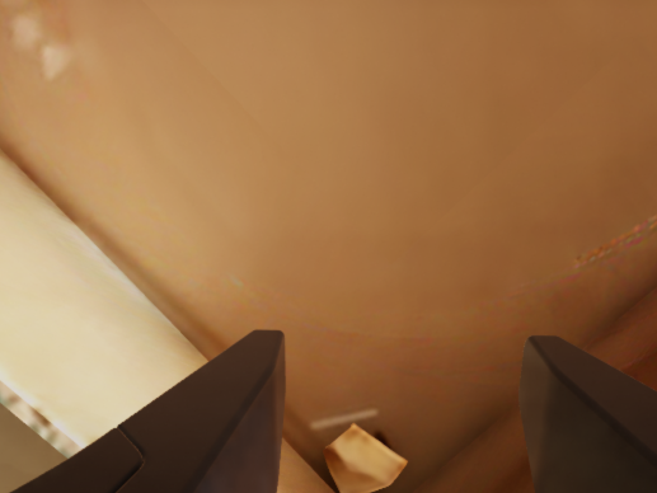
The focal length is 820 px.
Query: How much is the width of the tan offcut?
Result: 1.8 cm
